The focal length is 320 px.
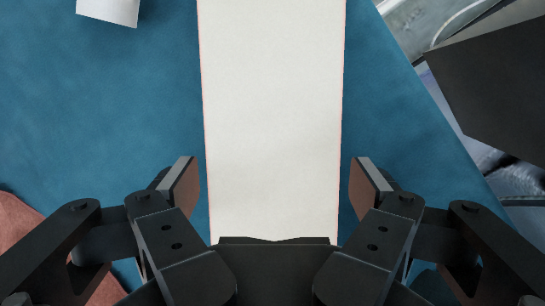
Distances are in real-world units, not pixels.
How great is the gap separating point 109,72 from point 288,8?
153mm

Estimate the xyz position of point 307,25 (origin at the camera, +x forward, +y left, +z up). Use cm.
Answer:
(11.4, -1.3, 4.6)

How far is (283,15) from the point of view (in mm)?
115

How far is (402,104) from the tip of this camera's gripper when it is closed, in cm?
8.7

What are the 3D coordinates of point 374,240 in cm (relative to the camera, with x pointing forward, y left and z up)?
(7.8, -2.5, -2.1)

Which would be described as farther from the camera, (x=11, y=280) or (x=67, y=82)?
(x=67, y=82)

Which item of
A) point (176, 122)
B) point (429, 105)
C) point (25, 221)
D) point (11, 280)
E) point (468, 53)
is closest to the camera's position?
point (11, 280)

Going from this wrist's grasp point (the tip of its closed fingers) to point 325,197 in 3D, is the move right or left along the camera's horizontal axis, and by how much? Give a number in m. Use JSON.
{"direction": "right", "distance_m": 0.020}

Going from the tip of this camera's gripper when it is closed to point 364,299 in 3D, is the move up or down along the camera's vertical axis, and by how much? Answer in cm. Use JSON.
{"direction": "down", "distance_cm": 1.6}

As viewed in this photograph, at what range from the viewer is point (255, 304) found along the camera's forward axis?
6.7cm

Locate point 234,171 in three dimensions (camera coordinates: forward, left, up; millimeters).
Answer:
(132, 16, -8)

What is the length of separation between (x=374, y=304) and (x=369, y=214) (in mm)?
35

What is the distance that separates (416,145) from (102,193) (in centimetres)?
21.9

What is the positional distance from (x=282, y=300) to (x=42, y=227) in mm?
72

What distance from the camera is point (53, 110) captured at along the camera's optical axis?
23.0cm

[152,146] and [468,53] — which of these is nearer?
[152,146]

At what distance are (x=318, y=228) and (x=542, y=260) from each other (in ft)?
0.23

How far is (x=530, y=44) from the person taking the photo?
0.730ft

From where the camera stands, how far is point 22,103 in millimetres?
233

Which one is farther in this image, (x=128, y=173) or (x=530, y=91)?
(x=530, y=91)

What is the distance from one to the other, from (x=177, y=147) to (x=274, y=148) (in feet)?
0.36

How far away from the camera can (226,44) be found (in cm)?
12.1

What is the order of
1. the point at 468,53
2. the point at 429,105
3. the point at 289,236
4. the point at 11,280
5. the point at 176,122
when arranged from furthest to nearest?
the point at 468,53 → the point at 176,122 → the point at 429,105 → the point at 289,236 → the point at 11,280

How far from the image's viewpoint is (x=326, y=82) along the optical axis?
11.7cm

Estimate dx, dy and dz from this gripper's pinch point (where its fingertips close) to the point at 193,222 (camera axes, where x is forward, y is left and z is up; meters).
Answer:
(0.072, 0.057, -0.039)

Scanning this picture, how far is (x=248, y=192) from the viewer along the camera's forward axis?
0.437 ft

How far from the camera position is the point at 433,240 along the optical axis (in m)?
0.10
